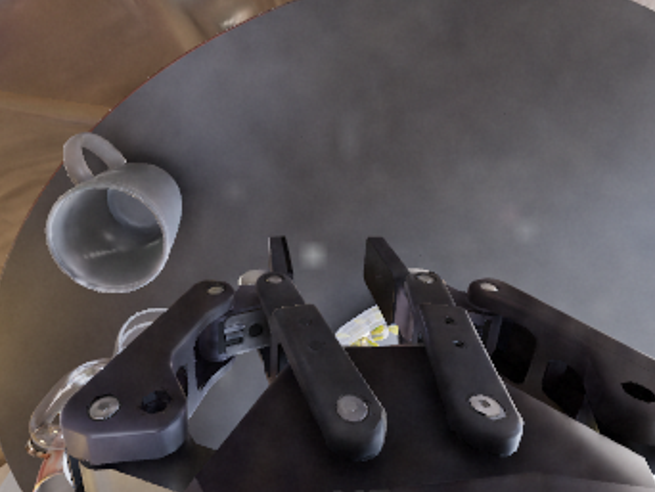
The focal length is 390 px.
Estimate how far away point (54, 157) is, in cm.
109.9
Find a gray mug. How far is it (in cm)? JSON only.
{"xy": [123, 205], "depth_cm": 38.3}
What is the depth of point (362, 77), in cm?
36.1
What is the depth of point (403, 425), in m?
0.07
